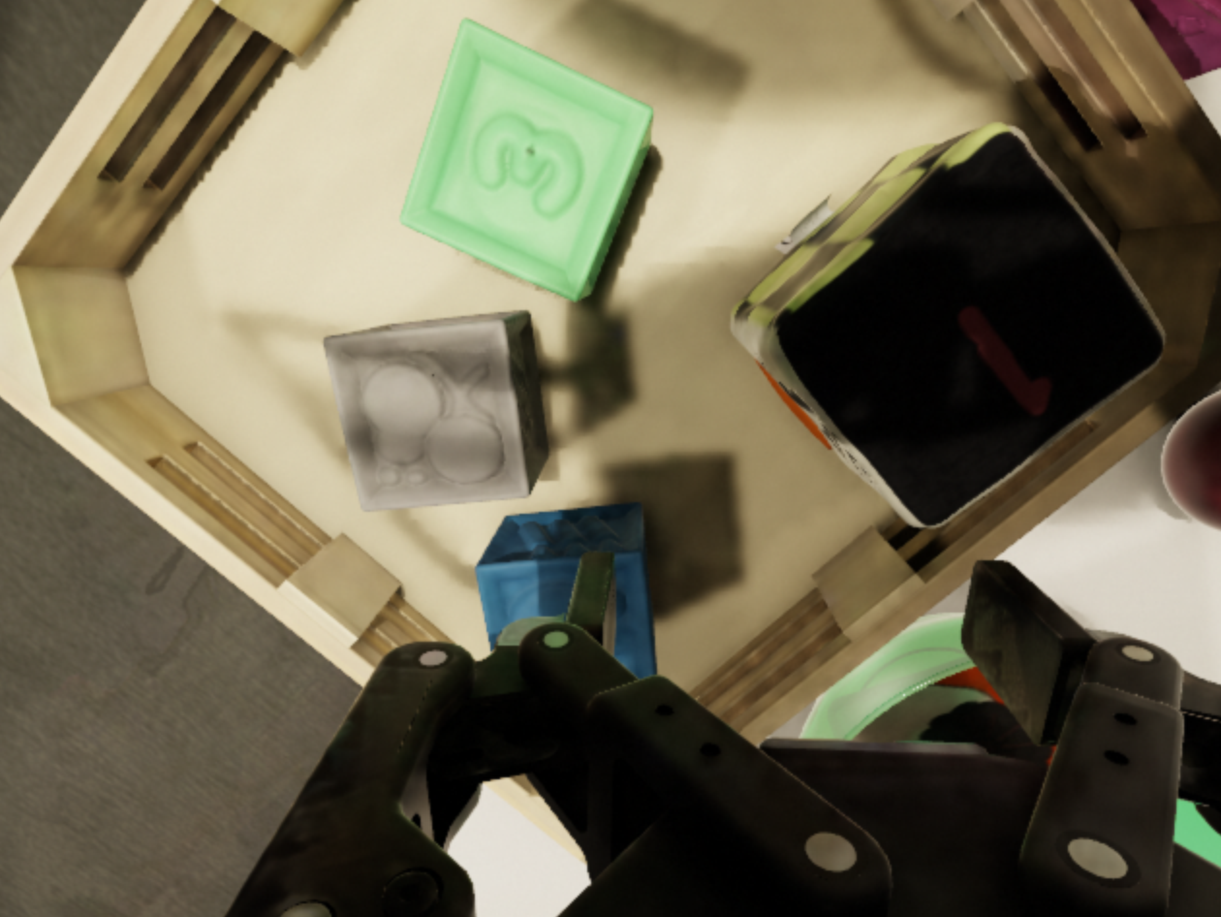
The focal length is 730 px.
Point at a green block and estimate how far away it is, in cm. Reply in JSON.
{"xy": [551, 208], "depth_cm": 20.4}
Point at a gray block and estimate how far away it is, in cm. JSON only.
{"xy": [464, 388], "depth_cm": 21.8}
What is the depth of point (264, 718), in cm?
119.2
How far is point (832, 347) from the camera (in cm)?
18.6
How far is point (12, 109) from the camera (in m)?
0.908
